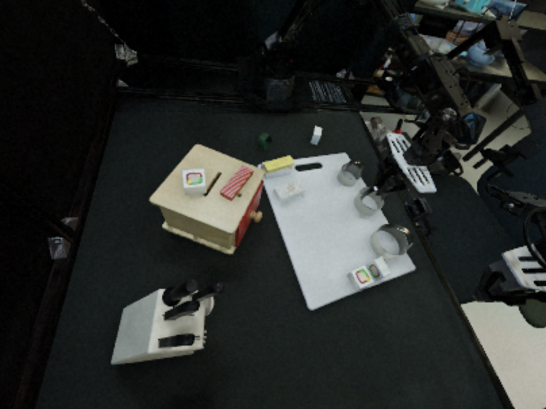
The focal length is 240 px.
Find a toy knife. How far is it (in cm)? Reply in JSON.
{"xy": [185, 339], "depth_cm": 25.2}
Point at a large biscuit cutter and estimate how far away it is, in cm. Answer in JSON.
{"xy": [398, 235], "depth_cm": 57.3}
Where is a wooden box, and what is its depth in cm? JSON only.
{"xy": [191, 213], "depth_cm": 39.8}
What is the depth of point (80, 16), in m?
0.528
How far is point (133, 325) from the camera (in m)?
0.326
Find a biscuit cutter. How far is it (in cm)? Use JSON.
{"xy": [357, 201], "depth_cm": 59.0}
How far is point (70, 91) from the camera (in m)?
0.480
